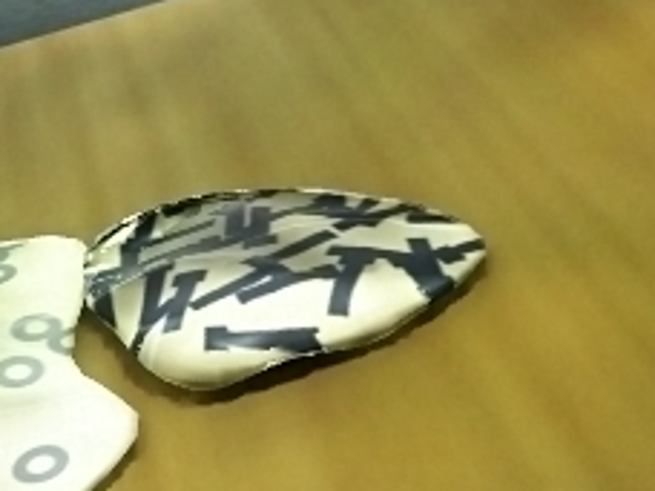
[request] what depth is the point at column 81, row 251 at
Answer in centimetres.
[reply] 33.5 centimetres
[request] what depth is the point at column 443, row 254 at
Answer in centimetres.
[reply] 29.9 centimetres
[request] what depth is the point at column 280, row 239 at
Answer in centimetres.
[reply] 30.9 centimetres
[request] what depth is the point at column 99, row 61 at
Answer in centimetres.
[reply] 44.3 centimetres
[request] what depth is the point at column 291, row 305 at
Answer in centimetres.
[reply] 28.5 centimetres
[request] what depth is the point at column 234, row 30 at
Answer in centimetres.
[reply] 44.2 centimetres
